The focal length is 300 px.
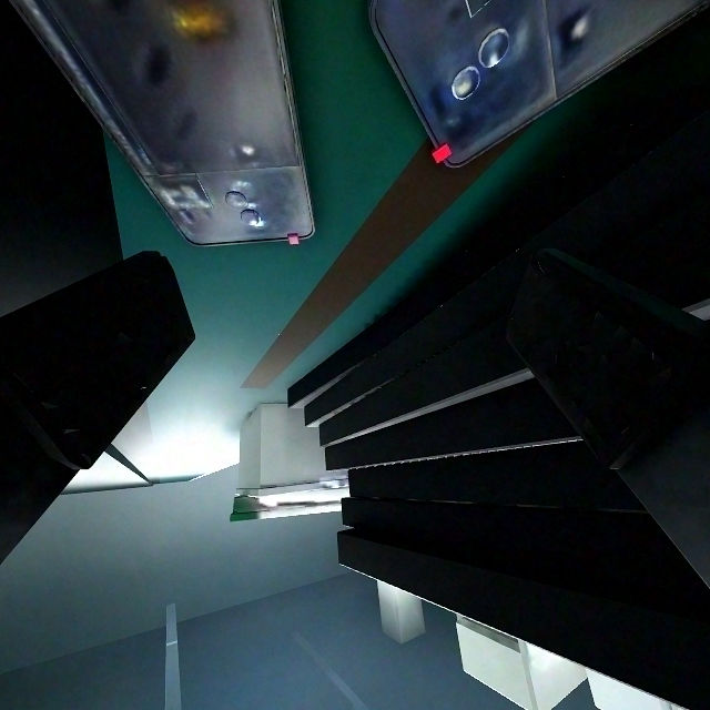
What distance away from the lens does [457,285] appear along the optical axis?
216mm

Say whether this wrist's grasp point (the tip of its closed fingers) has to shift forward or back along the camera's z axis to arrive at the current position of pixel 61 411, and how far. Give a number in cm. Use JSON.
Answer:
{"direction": "back", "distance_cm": 3.3}

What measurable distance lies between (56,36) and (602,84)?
0.647 feet

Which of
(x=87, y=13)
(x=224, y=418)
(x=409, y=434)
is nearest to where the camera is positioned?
(x=87, y=13)

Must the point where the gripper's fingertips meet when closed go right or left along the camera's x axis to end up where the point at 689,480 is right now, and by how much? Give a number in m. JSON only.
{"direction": "right", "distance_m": 0.046}

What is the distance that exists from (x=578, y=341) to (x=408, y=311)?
0.671ft

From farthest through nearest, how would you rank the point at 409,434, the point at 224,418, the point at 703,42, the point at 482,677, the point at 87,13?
the point at 224,418 → the point at 482,677 → the point at 409,434 → the point at 703,42 → the point at 87,13

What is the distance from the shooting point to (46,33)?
9.1 centimetres

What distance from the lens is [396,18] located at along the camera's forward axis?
9.6 cm

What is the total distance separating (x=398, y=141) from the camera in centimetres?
13.8

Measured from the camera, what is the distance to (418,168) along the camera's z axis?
0.495 feet

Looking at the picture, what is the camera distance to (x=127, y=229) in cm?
16.9

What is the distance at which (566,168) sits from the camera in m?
0.160

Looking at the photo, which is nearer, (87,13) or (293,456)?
(87,13)

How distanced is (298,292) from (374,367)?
0.334ft

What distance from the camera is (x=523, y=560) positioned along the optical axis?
0.181 meters

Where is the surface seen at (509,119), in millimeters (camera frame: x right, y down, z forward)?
(66, -100, 128)

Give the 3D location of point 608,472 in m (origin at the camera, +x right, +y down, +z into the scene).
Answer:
(0.124, 0.057, 0.147)

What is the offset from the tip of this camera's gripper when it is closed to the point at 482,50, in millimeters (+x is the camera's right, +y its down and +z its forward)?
(45, -90, 24)

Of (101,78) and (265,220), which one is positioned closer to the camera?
(101,78)

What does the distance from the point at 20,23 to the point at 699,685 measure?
1.063ft

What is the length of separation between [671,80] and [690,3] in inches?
1.37

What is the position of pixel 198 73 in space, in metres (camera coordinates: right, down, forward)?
(-0.054, -0.096, 0.103)

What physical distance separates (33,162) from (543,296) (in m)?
0.205

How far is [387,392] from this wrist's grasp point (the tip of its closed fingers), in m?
0.196

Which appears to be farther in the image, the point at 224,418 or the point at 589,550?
the point at 224,418

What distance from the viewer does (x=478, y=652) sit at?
1.472 feet
